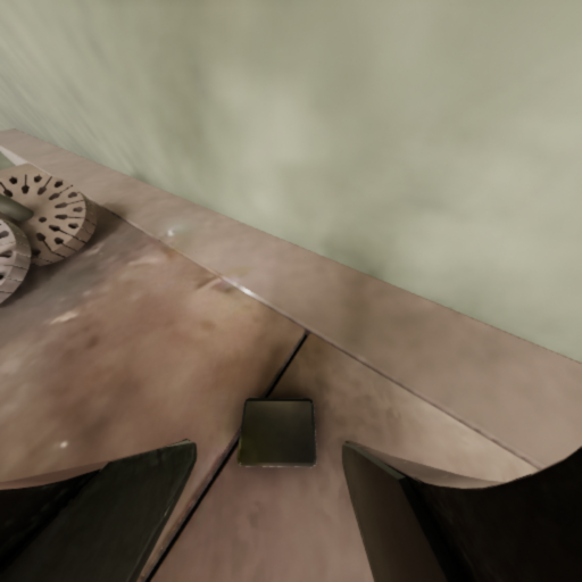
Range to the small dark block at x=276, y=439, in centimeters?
10.3
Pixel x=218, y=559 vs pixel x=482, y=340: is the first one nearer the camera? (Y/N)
Y
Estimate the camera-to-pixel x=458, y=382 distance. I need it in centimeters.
13.4
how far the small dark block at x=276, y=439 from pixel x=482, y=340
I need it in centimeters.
18.7
